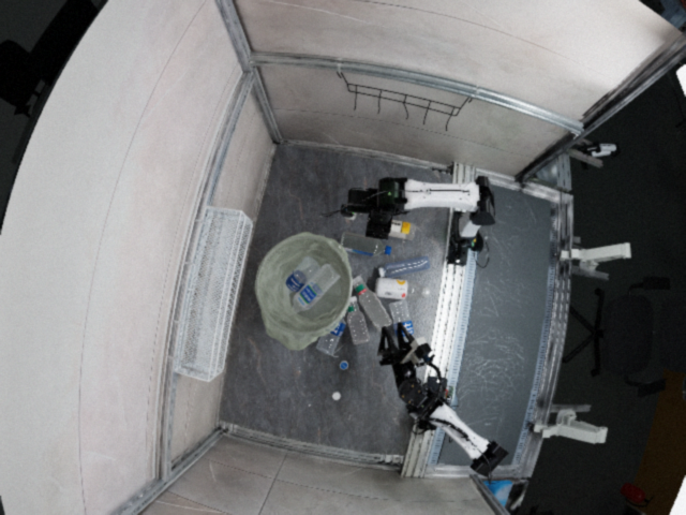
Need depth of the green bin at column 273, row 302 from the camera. 94.7 centimetres
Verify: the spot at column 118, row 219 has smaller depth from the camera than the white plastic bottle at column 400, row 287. Yep
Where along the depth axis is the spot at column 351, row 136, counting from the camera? 122.0 centimetres
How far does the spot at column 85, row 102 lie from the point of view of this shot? 33.6 centimetres
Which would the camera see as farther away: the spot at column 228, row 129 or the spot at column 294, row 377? The spot at column 294, row 377
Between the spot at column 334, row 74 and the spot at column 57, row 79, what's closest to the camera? The spot at column 57, row 79
